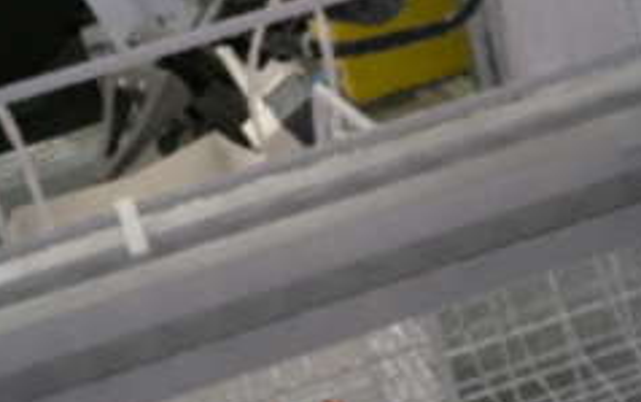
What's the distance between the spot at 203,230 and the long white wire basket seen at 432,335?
approx 66 millimetres
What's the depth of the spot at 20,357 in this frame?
Somewhere near 322 millimetres.
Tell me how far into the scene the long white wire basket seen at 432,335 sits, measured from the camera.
Maybe 373 millimetres.
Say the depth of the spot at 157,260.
Depth: 331 millimetres.
